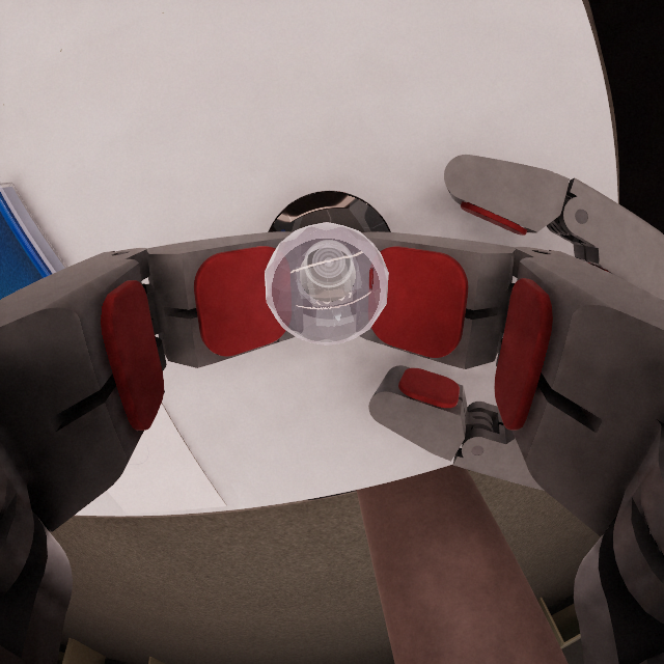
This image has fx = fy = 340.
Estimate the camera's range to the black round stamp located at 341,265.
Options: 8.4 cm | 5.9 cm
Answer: 8.4 cm
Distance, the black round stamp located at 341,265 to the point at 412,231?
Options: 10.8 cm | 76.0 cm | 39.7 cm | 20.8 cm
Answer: 10.8 cm
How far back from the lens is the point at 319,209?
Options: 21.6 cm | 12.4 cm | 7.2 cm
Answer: 12.4 cm
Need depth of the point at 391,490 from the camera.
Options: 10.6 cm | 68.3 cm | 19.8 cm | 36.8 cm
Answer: 36.8 cm
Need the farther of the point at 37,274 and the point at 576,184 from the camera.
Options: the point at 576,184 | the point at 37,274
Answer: the point at 37,274
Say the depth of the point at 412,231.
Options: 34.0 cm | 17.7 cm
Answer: 17.7 cm
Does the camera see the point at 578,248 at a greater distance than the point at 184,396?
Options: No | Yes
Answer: No
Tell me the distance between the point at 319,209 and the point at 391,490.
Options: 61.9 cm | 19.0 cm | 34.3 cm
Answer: 34.3 cm
